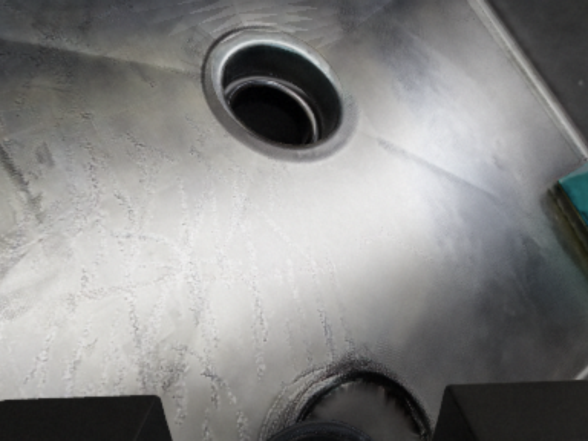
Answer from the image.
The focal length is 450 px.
Seen from the camera, the spot at [166, 244] lies at a depth of twenty-five centimetres.
The distance from the camera to the spot at [253, 253] is twenty-six centimetres.
The distance from the camera to the spot at [11, 88] is twenty-five centimetres.
The depth of the spot at [409, 394] is twenty-five centimetres.
With the spot at [68, 382] set to zero depth, the spot at [132, 19] sits at nine centimetres.
